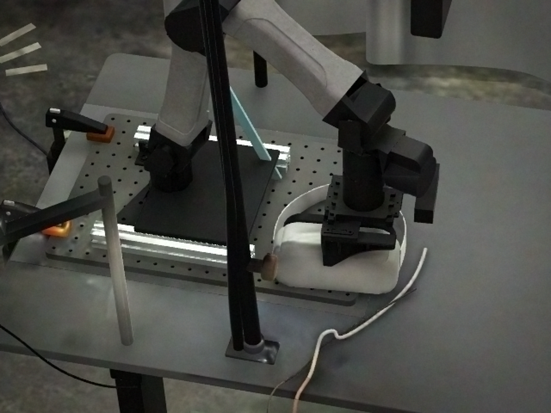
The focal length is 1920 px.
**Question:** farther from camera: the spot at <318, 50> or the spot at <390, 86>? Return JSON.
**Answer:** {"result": "spot at <390, 86>"}

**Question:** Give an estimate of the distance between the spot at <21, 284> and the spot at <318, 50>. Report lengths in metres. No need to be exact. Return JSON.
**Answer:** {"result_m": 0.6}

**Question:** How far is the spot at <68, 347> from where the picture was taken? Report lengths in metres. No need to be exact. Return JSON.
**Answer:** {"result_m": 2.6}

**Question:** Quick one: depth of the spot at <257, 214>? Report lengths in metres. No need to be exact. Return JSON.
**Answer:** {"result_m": 2.7}

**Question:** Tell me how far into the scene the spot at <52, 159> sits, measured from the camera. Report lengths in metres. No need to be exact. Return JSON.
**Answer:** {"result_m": 3.0}

